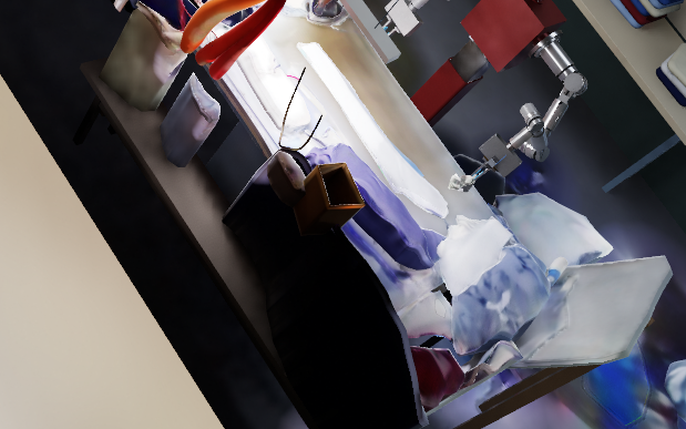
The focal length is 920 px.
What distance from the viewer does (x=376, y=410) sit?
297.7cm

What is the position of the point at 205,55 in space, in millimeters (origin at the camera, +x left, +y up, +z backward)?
(467, 539, -3112)

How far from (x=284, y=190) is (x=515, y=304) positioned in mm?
957

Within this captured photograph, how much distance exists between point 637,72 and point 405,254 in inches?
88.42

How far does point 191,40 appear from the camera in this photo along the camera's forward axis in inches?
123.16

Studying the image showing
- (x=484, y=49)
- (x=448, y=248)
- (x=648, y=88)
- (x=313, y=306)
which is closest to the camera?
(x=313, y=306)

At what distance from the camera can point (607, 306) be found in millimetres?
3387

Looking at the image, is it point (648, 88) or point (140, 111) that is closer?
point (140, 111)

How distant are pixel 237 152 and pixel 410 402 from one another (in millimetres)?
1227

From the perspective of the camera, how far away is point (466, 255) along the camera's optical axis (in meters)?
3.376

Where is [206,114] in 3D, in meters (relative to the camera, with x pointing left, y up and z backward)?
(0.480, 0.351, -3.224)

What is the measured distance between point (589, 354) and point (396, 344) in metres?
0.781

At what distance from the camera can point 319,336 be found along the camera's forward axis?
3.072 metres

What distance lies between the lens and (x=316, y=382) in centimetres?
314.0

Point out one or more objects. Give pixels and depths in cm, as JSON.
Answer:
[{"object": "small crumpled scrap", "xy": [458, 182], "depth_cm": 345.1}, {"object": "beige container", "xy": [142, 62], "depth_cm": 333.9}]

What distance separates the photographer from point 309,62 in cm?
353.3

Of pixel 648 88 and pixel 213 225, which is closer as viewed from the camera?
pixel 213 225

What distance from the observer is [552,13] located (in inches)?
140.46
